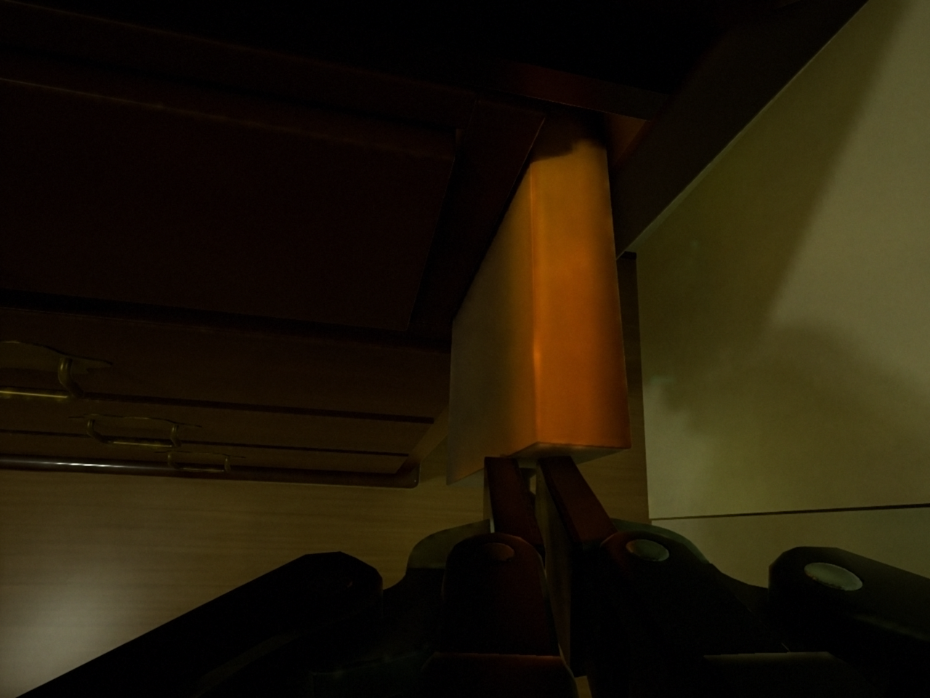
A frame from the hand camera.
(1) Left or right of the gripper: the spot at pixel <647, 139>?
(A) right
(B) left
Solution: A
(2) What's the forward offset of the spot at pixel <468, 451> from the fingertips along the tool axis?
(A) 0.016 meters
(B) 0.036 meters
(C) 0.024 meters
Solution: B
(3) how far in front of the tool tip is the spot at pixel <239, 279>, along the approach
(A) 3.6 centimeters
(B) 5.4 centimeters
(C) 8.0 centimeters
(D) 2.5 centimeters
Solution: B
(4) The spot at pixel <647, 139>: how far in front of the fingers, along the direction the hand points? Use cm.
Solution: 0.7 centimeters
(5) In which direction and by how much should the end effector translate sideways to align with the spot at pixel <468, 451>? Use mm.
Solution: left 12 millimeters
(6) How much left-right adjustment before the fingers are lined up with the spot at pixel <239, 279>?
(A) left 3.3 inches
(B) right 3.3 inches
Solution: A
